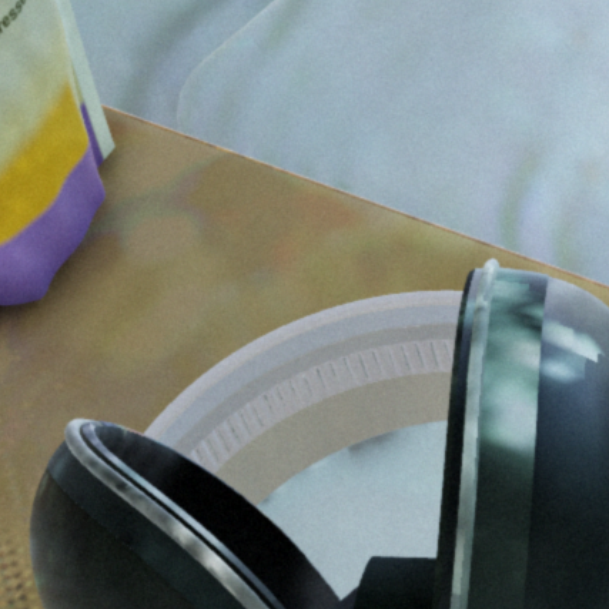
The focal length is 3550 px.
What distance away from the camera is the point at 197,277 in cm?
87.8

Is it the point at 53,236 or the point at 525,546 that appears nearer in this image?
the point at 525,546

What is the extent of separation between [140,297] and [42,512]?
1.059 ft

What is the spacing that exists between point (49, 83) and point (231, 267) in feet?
0.210

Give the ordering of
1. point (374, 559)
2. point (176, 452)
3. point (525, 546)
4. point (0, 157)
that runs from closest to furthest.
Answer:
1. point (525, 546)
2. point (374, 559)
3. point (176, 452)
4. point (0, 157)

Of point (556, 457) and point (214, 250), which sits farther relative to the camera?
point (214, 250)

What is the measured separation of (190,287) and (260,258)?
0.019m

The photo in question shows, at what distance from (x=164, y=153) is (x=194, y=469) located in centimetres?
27.3

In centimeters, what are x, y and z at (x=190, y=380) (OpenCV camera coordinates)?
(-2.8, 1.8, 85.7)

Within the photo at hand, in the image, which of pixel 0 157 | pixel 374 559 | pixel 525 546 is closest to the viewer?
pixel 525 546

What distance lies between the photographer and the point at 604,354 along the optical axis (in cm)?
54.0

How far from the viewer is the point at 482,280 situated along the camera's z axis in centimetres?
55.2

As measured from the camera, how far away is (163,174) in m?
0.904

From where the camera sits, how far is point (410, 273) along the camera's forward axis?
863 millimetres

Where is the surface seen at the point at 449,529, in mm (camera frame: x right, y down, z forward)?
(21, 32, 504)

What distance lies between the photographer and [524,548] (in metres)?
0.504

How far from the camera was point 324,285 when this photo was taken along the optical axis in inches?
34.11

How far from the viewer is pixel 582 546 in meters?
0.508

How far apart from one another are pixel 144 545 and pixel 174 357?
34.6cm

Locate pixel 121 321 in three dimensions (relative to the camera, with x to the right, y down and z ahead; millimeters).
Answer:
(-45, 4, 874)

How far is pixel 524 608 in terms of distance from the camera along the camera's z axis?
50.5cm

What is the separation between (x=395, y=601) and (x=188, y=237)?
350mm

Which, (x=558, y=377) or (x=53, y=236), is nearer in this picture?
(x=558, y=377)
